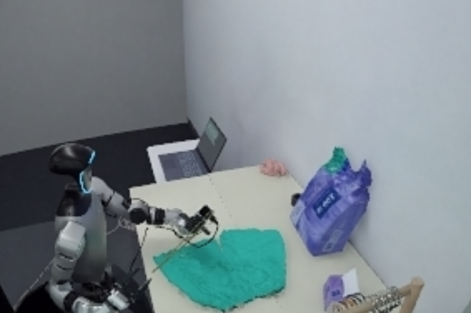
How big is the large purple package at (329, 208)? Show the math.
Actual size: about 33.8 cm
Edge pixels: (306, 247), (353, 169)
Size in the image = sqrt((353 - 306)^2 + (247 - 169)^2) = 91 px
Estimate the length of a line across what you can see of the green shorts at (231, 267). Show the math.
Actual size: about 42.5 cm
Edge pixels: (176, 287), (286, 249)
Size in the image = sqrt((286 - 176)^2 + (287 - 249)^2) = 116 px
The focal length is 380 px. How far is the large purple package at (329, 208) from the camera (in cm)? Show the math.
Depth = focal length * actual size / size in the image = 380 * 33.8 / 91 = 141.1 cm
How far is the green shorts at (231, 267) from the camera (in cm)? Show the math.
Depth = focal length * actual size / size in the image = 380 * 42.5 / 116 = 139.2 cm
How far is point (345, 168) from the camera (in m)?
1.37
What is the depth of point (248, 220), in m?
1.60
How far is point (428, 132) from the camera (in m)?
0.96
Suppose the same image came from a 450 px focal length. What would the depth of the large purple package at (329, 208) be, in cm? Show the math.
Depth = focal length * actual size / size in the image = 450 * 33.8 / 91 = 167.1 cm
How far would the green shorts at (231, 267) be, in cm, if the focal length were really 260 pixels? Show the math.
Depth = focal length * actual size / size in the image = 260 * 42.5 / 116 = 95.3 cm
